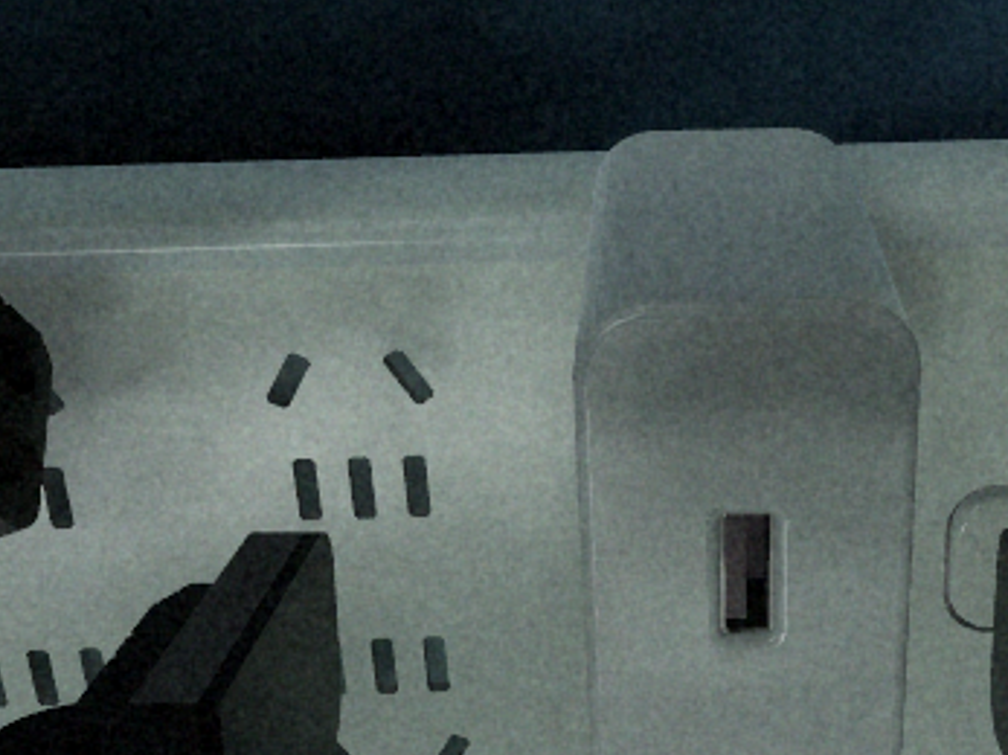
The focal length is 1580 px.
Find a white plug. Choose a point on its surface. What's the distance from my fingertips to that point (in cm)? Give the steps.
Where the fingertips would meet: pixel (666, 626), depth ~ 15.3 cm
White plug: pixel (800, 329), depth ~ 12.6 cm
Ahead = object depth - fingertip depth = 12.6 - 15.3 = -2.7 cm
Right of the fingertips ~ 1.1 cm
Down from the fingertips ~ -2.8 cm
Distance = sqrt(ahead**2 + right**2 + down**2) = sqrt((-2.7)**2 + 1.1**2 + (-2.8)**2) = 4.0 cm
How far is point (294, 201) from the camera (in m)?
0.18
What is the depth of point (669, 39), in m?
0.20
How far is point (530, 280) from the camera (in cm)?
17.8
